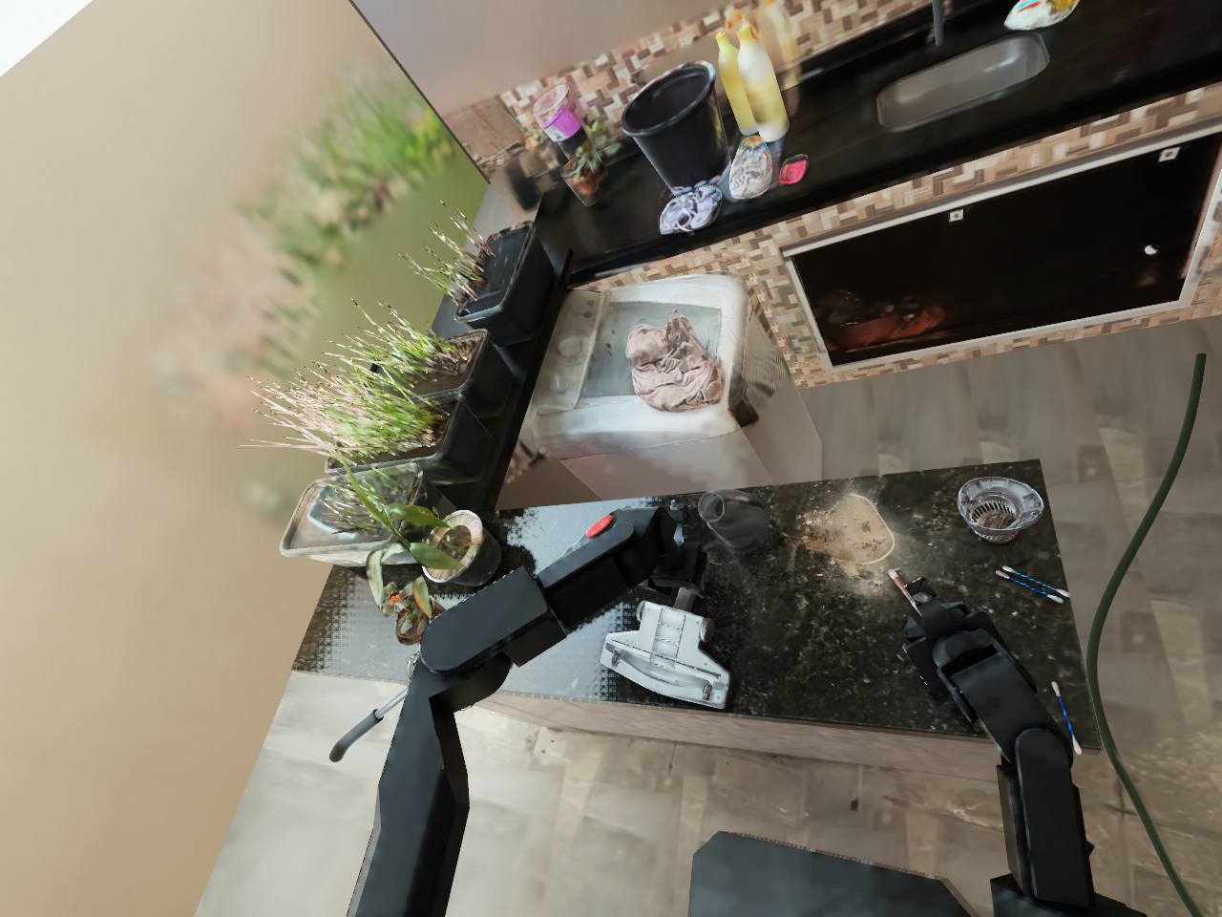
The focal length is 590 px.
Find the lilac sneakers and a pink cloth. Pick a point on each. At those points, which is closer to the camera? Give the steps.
Lilac sneakers: pixel (689, 207), depth ≈ 168.8 cm
Pink cloth: pixel (669, 376), depth ≈ 143.4 cm
Depths: 143.4 < 168.8
Answer: pink cloth
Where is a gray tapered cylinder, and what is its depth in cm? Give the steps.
Position in the image: (744, 520)
Opposite edges: (712, 532), (760, 499)
Span in pixels = √((760 − 712)² + (532 − 499)²) = 58 px
Physical span ≈ 9.5 cm
Depth = focal length × physical span ÷ span in pixels = 590 × 9.5 ÷ 58 = 96.6 cm
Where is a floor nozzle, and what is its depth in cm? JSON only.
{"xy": [683, 658], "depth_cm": 91.3}
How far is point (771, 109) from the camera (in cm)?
165.1
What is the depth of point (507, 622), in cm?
73.4
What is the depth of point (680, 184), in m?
1.751
